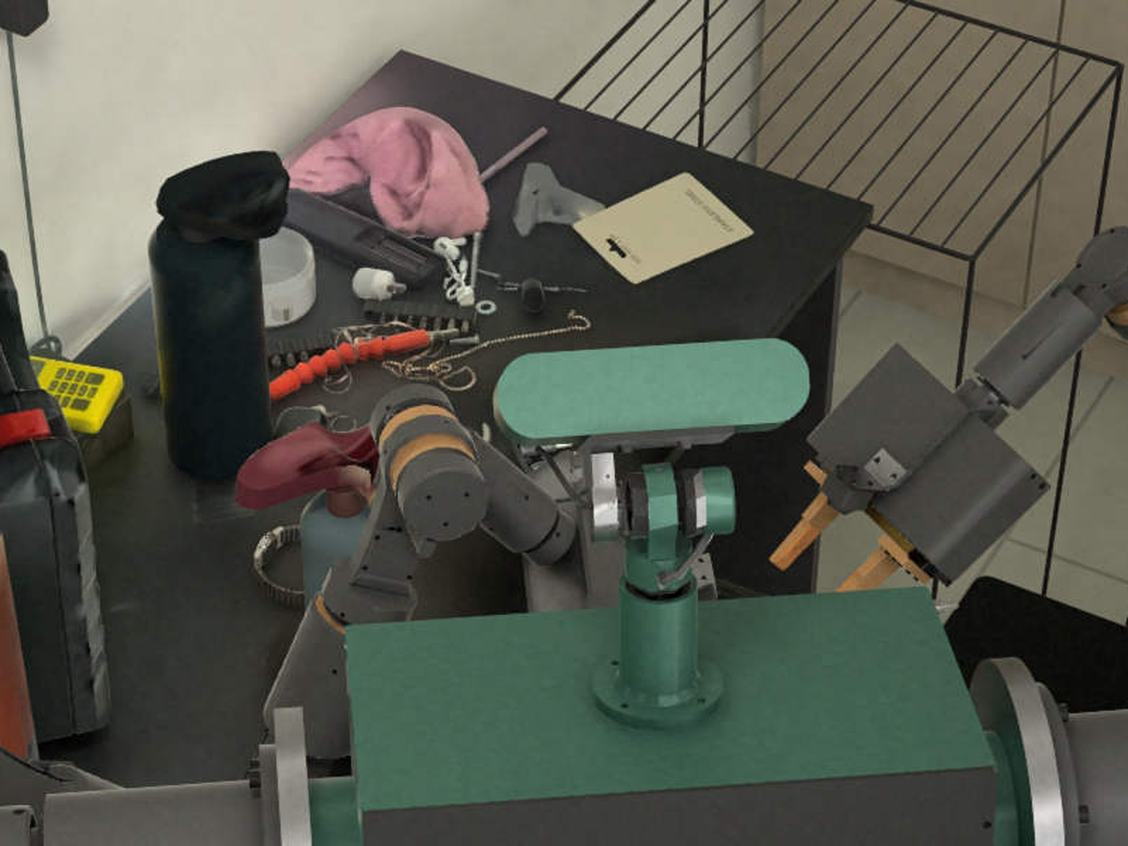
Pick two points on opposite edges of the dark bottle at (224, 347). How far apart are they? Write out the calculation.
Actual span: about 8.1 cm
Opposite edges: (157, 352), (266, 344)
Span in the image = sqrt((266 - 157)^2 + (352 - 344)^2) = 109 px
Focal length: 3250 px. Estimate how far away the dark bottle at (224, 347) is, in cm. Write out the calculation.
Depth = focal length * actual span / span in the image = 3250 * 8.1 / 109 = 241.5 cm
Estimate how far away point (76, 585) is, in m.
2.159
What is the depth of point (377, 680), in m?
1.696
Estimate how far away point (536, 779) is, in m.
1.616
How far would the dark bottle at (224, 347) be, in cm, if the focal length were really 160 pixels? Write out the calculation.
Depth = focal length * actual span / span in the image = 160 * 8.1 / 109 = 11.9 cm
